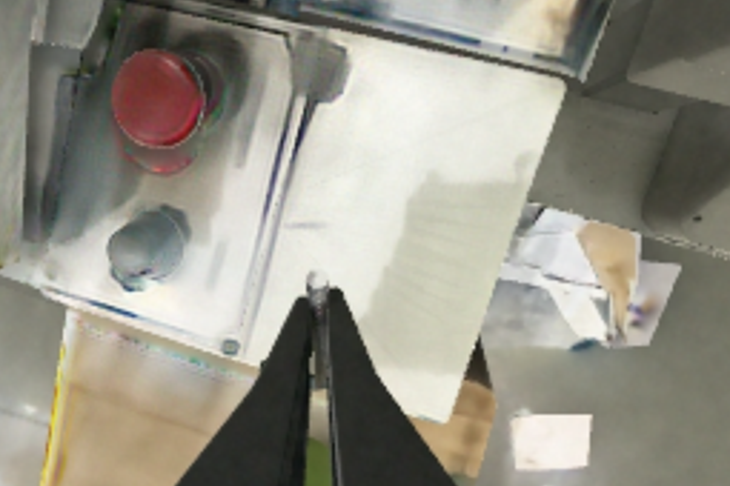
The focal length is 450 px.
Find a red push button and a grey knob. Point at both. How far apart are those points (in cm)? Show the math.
Red push button: pixel (176, 95), depth ~ 16.9 cm
Grey knob: pixel (147, 244), depth ~ 18.7 cm
Offset across the image ~ 5.9 cm
Depth offset = 18.7 - 16.9 = 1.8 cm
Distance = sqrt(offset across the image**2 + depth offset**2) = sqrt(5.9**2 + 1.8**2) = 6.2 cm
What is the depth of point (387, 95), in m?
0.181
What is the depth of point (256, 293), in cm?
20.2
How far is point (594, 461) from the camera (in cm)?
105.6
